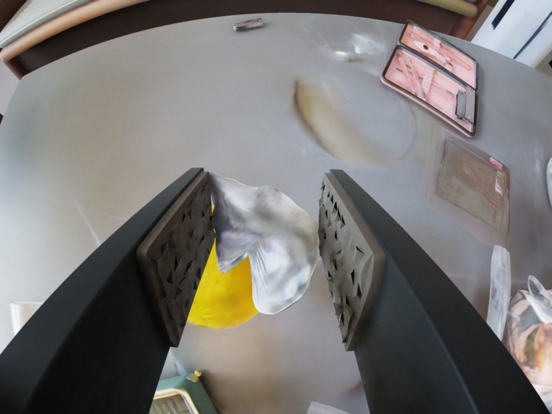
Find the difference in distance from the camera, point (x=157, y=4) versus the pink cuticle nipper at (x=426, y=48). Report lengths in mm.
398
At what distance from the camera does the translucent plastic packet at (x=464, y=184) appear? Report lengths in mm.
255
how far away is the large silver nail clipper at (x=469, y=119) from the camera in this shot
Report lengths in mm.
274
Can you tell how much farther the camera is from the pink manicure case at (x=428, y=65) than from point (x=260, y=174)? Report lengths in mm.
55
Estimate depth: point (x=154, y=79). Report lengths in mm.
294
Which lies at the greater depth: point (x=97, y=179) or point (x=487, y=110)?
point (x=487, y=110)
